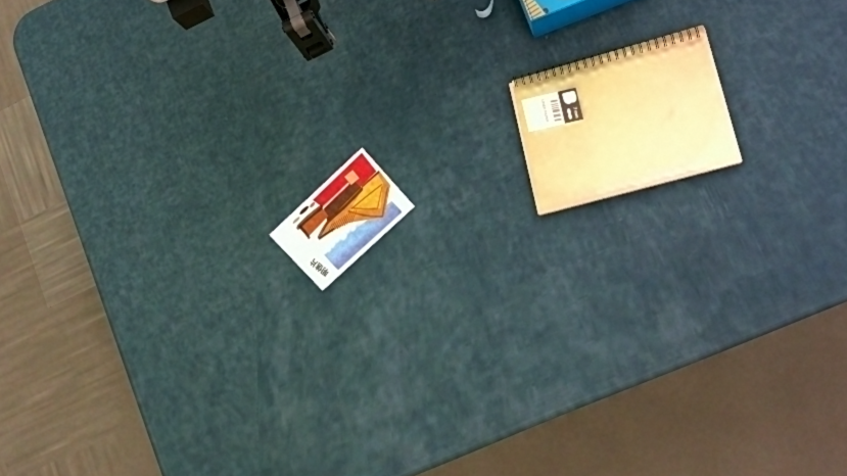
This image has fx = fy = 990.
Test: the white picture card width greater than 4 cm? True or false?
Answer: True
I need the width of the tan spiral notebook. Round it.
Answer: Roughly 21 cm.
Can u tell how long the white picture card is
Round it.
Answer: 15 cm end to end.
